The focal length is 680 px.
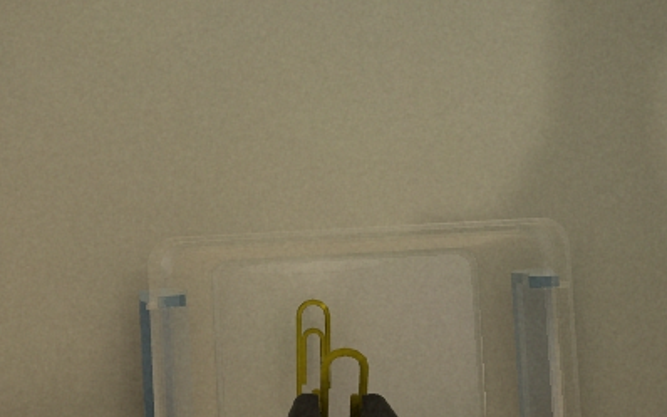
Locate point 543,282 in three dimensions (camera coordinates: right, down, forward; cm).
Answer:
(4.0, 1.4, 13.3)

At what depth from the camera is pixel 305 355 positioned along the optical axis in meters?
0.161

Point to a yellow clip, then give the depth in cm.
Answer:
(332,355), 9.7 cm

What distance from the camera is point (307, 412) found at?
0.093 m

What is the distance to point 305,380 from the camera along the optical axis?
160 millimetres

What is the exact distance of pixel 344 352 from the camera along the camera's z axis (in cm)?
9.7

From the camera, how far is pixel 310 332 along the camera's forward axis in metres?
0.161

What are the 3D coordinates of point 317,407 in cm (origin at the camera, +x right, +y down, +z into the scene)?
(-0.2, 2.8, 9.5)

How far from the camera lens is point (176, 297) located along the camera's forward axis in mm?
129

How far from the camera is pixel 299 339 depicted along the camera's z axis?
0.161 m

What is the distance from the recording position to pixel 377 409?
0.095 meters
